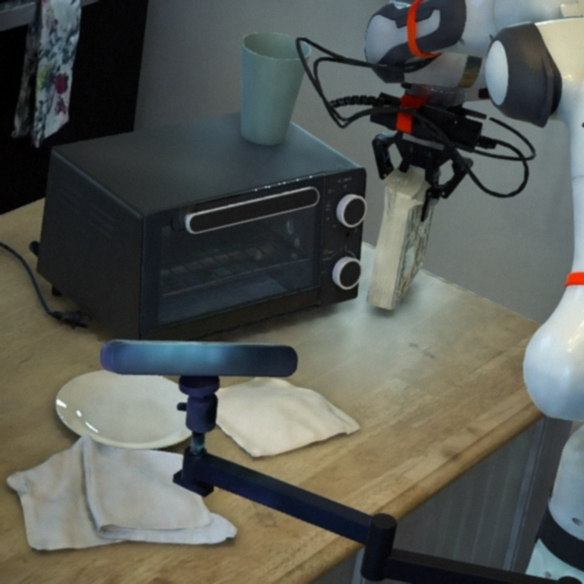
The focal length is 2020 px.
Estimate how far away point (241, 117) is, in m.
2.647
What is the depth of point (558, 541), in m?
2.130
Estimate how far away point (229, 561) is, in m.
2.186
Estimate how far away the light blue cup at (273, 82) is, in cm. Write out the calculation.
Physical size ~ 14.8 cm
Endpoints: (273, 32), (273, 144)
Size in pixels = 144 - 32 = 112 px
Distance = focal length * physical size / size in pixels = 2020 * 14.8 / 112 = 266.9 cm
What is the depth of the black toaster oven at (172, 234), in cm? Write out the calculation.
Physical size ~ 42.9 cm
Endpoints: (37, 260), (364, 199)
Size in pixels = sqrt((364 - 37)**2 + (260 - 199)**2) = 333 px
Distance = focal length * physical size / size in pixels = 2020 * 42.9 / 333 = 260.2 cm
